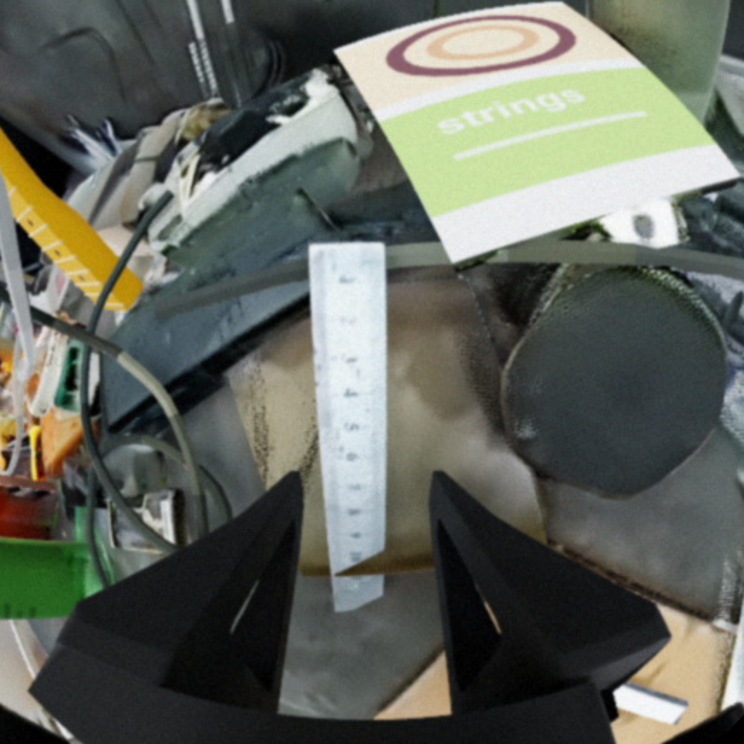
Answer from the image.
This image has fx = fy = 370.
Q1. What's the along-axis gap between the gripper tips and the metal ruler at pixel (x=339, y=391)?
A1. 0.2 in.

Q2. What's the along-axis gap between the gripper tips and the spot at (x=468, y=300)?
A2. 1.8 in.

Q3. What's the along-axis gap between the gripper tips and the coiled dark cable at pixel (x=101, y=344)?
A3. 1.6 in.

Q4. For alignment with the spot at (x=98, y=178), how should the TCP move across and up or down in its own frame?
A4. 10.6 in left, then 5.2 in up.

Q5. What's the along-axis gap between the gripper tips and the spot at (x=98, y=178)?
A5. 9.4 in.

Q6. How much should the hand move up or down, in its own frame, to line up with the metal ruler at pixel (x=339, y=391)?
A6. 1.2 in up.

